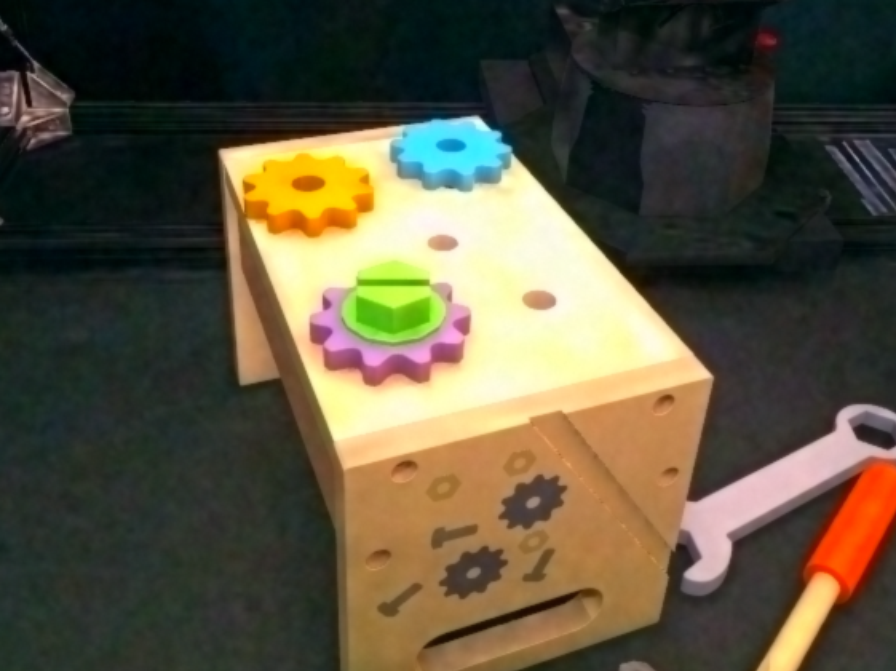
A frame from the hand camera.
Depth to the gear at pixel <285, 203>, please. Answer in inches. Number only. 15.6
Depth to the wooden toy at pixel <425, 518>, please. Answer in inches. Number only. 12.4
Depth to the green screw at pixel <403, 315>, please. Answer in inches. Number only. 12.8
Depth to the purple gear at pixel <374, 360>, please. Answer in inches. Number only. 12.6
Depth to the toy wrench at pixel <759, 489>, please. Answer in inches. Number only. 17.8
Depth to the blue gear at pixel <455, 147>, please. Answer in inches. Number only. 18.0
